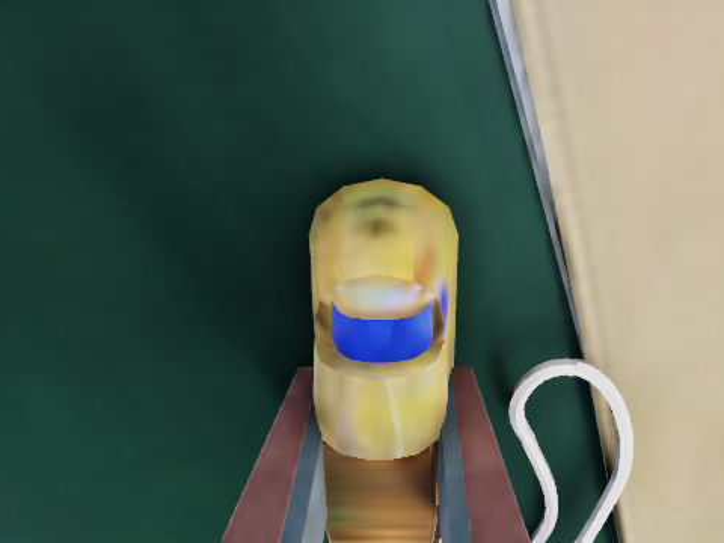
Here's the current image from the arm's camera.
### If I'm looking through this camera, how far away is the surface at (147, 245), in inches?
It's roughly 6.4 in from the lens.

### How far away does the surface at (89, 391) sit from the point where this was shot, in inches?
7.2 in or so.

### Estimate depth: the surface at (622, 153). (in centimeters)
About 13.5 cm from the camera.

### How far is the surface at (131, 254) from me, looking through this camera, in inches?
Estimated at 6.4 in.

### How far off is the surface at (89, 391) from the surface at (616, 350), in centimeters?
Roughly 11.9 cm in a straight line.

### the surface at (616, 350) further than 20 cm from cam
Nope.

